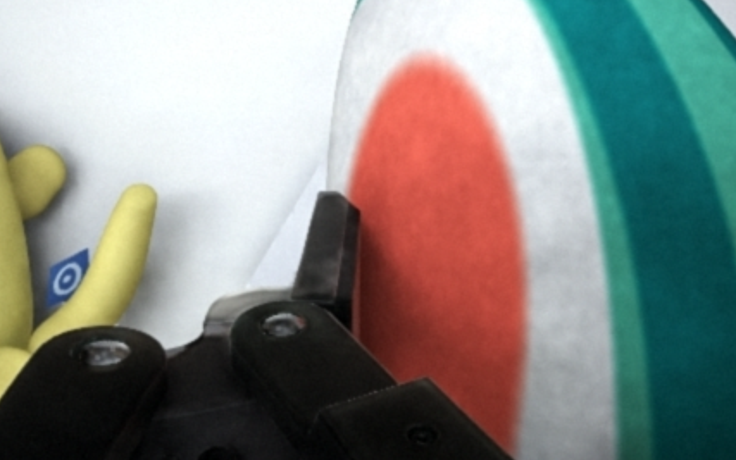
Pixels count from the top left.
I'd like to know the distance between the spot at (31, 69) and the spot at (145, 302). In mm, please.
76 mm
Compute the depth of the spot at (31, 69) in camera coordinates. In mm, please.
312 mm
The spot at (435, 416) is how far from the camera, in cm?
9.6 cm
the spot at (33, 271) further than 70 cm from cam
no
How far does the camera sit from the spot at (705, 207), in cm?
12.7 cm
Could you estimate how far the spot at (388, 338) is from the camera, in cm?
14.6 cm
